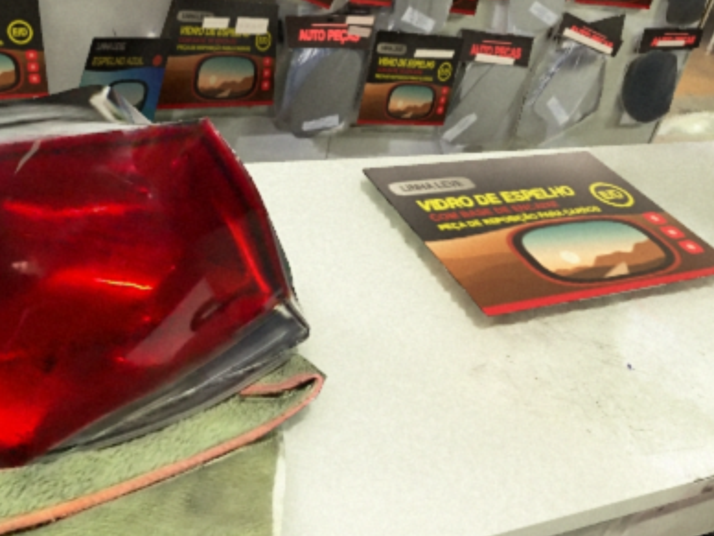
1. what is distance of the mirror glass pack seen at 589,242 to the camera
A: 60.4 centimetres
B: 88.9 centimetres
A: 60.4 centimetres
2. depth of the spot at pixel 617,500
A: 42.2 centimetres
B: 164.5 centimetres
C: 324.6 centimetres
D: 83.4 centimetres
A: 42.2 centimetres
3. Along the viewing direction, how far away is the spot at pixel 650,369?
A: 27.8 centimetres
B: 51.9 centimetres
B: 51.9 centimetres
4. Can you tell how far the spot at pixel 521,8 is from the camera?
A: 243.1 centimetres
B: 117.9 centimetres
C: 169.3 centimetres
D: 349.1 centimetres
C: 169.3 centimetres
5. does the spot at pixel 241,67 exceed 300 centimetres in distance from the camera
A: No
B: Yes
A: No
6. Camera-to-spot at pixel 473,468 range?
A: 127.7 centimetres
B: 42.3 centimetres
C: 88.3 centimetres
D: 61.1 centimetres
B: 42.3 centimetres
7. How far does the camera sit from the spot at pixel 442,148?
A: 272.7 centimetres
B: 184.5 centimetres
B: 184.5 centimetres
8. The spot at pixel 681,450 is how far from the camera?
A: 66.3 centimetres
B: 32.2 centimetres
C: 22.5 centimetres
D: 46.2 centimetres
D: 46.2 centimetres
